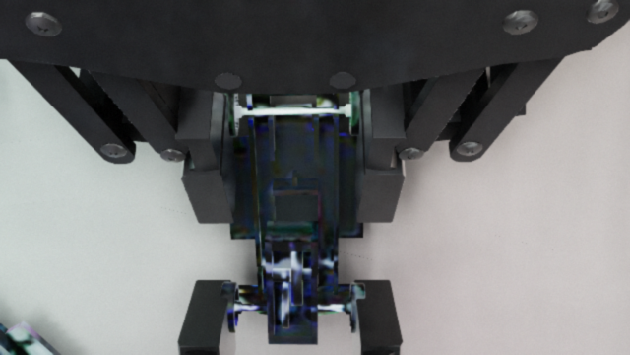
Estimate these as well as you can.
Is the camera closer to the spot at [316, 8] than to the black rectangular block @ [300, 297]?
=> yes
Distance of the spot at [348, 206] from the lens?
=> around 0.161 meters
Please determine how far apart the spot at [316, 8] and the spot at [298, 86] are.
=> around 0.016 meters
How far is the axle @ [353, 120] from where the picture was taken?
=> around 0.145 meters
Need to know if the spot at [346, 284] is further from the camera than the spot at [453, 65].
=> yes
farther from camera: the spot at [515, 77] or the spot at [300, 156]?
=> the spot at [300, 156]
